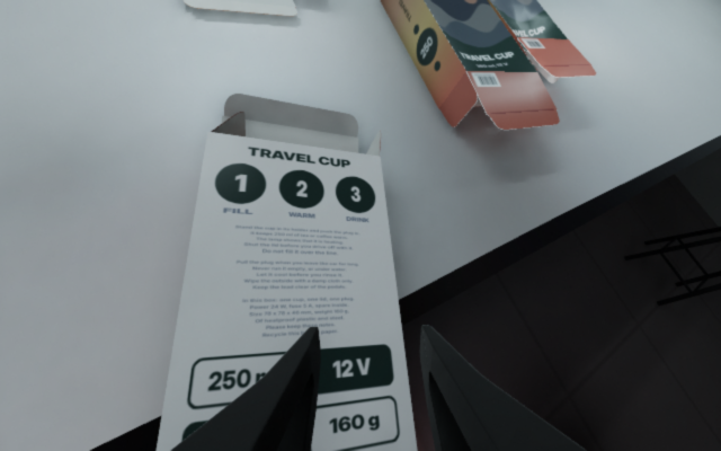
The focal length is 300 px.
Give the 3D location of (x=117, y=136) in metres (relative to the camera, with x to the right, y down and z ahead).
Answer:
(-0.179, -0.065, 0.219)

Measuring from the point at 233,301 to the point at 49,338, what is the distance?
4.36 inches

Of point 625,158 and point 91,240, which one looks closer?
point 91,240

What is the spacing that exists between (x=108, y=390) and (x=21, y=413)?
0.114 ft

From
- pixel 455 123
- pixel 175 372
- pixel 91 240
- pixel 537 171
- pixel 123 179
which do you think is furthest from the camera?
pixel 537 171

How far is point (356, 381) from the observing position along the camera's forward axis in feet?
0.499

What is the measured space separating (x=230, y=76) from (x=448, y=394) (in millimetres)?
306

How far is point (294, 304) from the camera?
6.18 inches

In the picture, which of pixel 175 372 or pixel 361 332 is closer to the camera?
pixel 175 372

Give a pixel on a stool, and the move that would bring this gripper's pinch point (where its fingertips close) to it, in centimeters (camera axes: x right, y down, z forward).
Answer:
(717, 286), offset (154.7, 22.6, 118.3)

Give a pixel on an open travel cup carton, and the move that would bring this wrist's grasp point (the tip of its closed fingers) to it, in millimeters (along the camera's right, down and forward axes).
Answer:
[474,49], offset (132, -249, 244)

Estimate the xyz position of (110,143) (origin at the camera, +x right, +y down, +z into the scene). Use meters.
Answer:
(-0.182, -0.059, 0.216)

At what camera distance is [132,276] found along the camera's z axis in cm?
18.7

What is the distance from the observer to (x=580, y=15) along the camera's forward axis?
64.1 centimetres

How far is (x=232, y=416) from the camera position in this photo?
0.057 m

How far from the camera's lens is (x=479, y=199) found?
313mm

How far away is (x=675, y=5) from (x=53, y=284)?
1.624 metres

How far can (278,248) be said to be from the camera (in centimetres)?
16.7

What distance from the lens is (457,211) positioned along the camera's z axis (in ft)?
0.973
